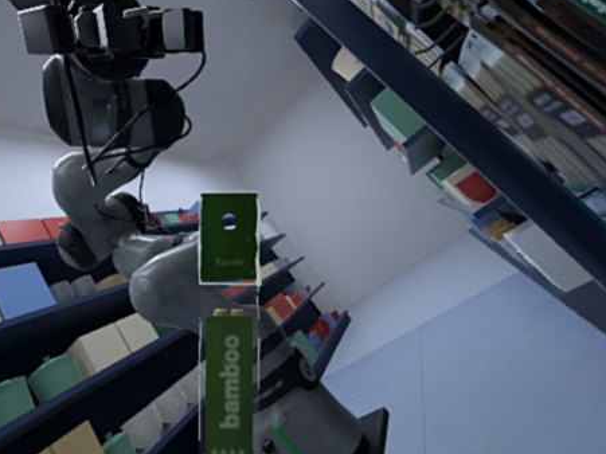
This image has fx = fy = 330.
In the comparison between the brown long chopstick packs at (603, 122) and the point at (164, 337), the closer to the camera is the brown long chopstick packs at (603, 122).
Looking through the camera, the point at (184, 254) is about 49.6 centimetres away.
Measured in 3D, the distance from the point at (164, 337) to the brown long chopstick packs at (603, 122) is 172.7 centimetres.
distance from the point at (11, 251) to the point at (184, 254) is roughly 134.3 centimetres
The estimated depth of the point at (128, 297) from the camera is 177.6 centimetres.
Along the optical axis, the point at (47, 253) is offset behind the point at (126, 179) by 87.4 centimetres.
